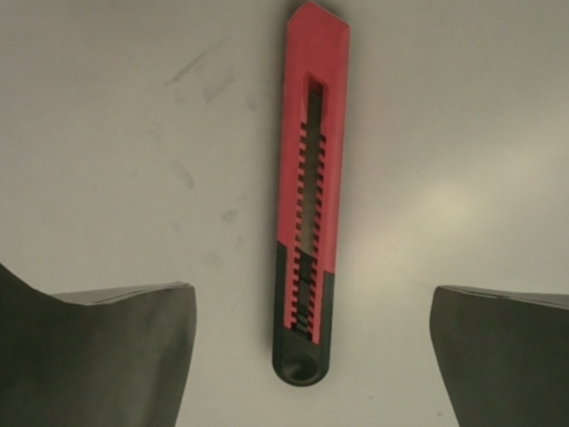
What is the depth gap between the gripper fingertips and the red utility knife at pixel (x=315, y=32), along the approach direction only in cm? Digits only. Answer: 8.2
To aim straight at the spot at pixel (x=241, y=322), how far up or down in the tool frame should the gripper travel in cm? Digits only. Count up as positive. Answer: -9.5
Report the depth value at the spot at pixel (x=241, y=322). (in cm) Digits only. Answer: 22.1
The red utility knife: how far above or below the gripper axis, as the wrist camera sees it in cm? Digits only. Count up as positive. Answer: 3.1
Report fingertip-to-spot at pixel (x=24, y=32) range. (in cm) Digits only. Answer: 14.5
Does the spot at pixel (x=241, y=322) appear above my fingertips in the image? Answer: no
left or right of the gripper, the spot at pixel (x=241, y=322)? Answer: left
